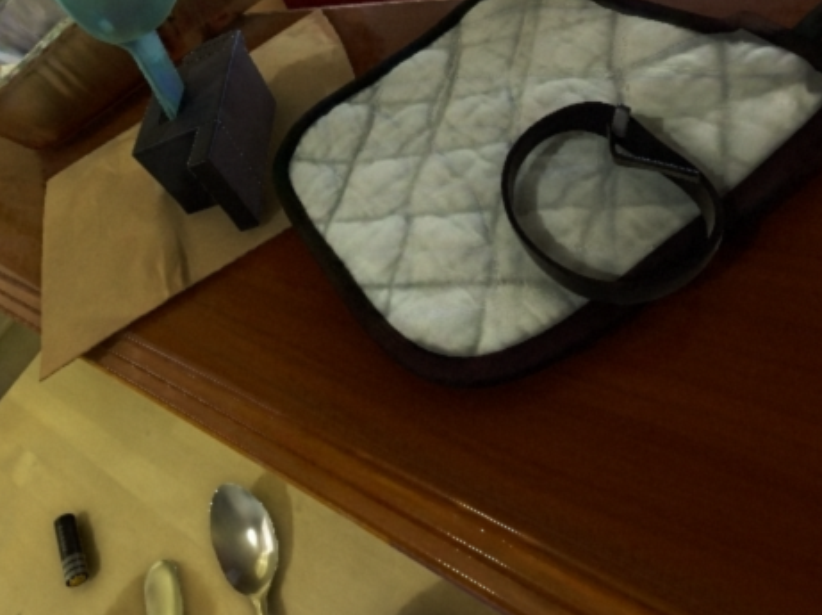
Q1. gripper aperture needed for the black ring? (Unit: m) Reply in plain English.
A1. 0.066 m, roughly.

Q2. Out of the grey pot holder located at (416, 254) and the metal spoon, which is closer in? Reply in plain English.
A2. The grey pot holder.

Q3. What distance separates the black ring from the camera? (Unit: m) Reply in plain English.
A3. Its depth is about 0.159 m.

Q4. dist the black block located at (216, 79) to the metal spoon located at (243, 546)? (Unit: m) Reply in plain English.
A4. The distance is about 0.270 m.

